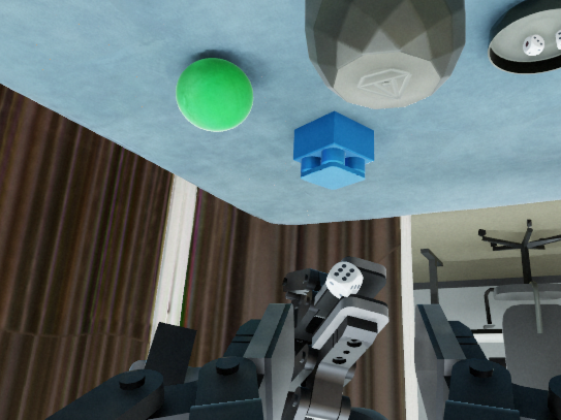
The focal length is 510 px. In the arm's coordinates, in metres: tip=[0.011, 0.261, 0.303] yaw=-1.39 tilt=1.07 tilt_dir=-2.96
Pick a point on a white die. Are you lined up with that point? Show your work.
White die: at (339, 280)
Where the gripper would land if lowered straight down: above the image
Gap right in the image: about -0.006 m
Gap up in the image: about -0.056 m
Image right, in the arm's axes = (cos(yaw), sin(yaw)) = (cos(-1.39), sin(-1.39)) = (0.180, -0.984)
Image up, in the arm's axes = (-sin(yaw), cos(yaw)) = (0.984, 0.180)
Move = gap right * image right + gap up * image up = -0.006 * (0.180, -0.984) + (-0.056) * (0.984, 0.180) = (-0.056, -0.004) m
Goal = tip + move = (0.011, 0.261) + (-0.056, -0.004) = (-0.045, 0.257) m
Length of the move = sqrt((-0.056)^2 + (-0.004)^2) = 0.056 m
Lined up (within 0.02 m)? 0.056 >= 0.02, so no
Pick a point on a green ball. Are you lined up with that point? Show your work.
Green ball: at (200, 95)
Where the gripper would land if lowered straight down: above the image
Gap right in the image: about -0.123 m
Gap up in the image: about -0.203 m
Image right, in the arm's axes = (cos(yaw), sin(yaw)) = (cos(-1.39), sin(-1.39)) = (0.180, -0.984)
Image up, in the arm's axes = (-sin(yaw), cos(yaw)) = (0.984, 0.180)
Move = gap right * image right + gap up * image up = -0.123 * (0.180, -0.984) + (-0.203) * (0.984, 0.180) = (-0.222, 0.084) m
Goal = tip + move = (0.011, 0.261) + (-0.222, 0.084) = (-0.211, 0.345) m
Length of the move = sqrt((-0.222)^2 + 0.084^2) = 0.237 m
Lined up (within 0.02 m)? 0.237 >= 0.02, so no
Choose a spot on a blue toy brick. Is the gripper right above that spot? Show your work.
Blue toy brick: at (340, 146)
Where the gripper would land if lowered straight down: above the image
Gap right in the image: about -0.013 m
Gap up in the image: about -0.319 m
Image right, in the arm's axes = (cos(yaw), sin(yaw)) = (cos(-1.39), sin(-1.39)) = (0.180, -0.984)
Image up, in the arm's axes = (-sin(yaw), cos(yaw)) = (0.984, 0.180)
Move = gap right * image right + gap up * image up = -0.013 * (0.180, -0.984) + (-0.319) * (0.984, 0.180) = (-0.316, -0.045) m
Goal = tip + move = (0.011, 0.261) + (-0.316, -0.045) = (-0.305, 0.216) m
Length of the move = sqrt((-0.316)^2 + (-0.045)^2) = 0.319 m
Lined up (within 0.02 m)? 0.319 >= 0.02, so no
